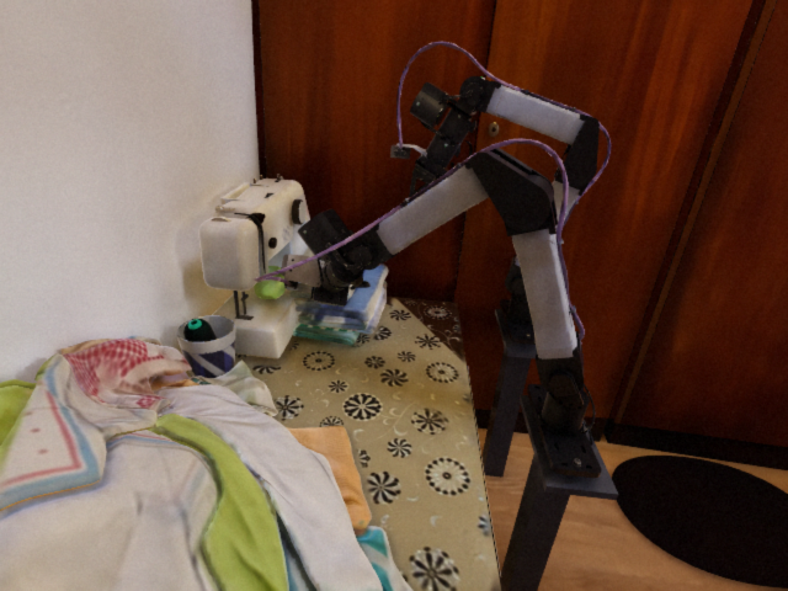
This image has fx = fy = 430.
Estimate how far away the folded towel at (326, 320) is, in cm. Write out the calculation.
Physical size ~ 14.9 cm
Edges: (299, 318), (366, 325)
Size in the image = sqrt((366 - 299)**2 + (325 - 318)**2) = 67 px
Depth = focal length * physical size / size in the image = 430 * 14.9 / 67 = 95.6 cm
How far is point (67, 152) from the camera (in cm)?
51.0
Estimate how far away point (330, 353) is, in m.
0.896
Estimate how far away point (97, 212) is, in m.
0.570
